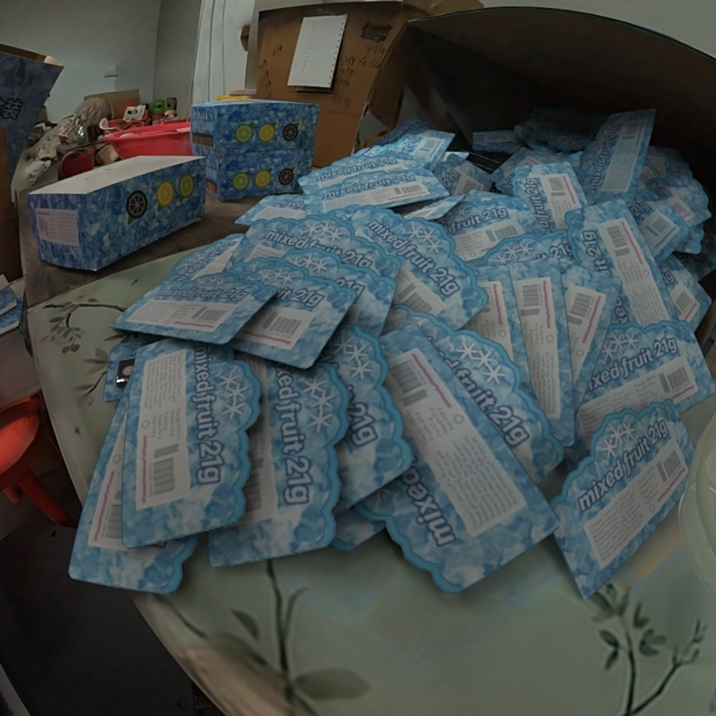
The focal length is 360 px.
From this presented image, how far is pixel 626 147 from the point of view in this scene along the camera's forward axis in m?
0.245

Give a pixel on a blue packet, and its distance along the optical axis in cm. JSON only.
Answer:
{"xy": [610, 510], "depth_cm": 15.8}

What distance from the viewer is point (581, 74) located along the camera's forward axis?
1.119 ft

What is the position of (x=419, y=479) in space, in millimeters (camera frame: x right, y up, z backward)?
(29, -58, -164)

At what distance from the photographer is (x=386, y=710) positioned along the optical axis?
0.324 feet

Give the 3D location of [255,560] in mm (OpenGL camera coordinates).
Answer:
(-45, -88, -137)

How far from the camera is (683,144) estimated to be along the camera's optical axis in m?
0.376

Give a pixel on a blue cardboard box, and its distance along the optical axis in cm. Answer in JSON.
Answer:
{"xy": [161, 193], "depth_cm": 37.8}

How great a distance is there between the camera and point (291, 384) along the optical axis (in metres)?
0.196

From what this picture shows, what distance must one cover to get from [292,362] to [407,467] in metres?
0.085

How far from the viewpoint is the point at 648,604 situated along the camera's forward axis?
0.424 feet

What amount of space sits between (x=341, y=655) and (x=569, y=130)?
0.561 m

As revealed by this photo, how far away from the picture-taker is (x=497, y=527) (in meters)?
0.143

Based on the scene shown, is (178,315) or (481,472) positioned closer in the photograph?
(481,472)

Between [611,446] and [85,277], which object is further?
[85,277]

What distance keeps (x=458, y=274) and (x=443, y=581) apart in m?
0.189

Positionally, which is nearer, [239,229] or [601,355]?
[601,355]

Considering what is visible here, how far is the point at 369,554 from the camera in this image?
0.519ft

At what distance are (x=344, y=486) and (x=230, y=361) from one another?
10.1 cm
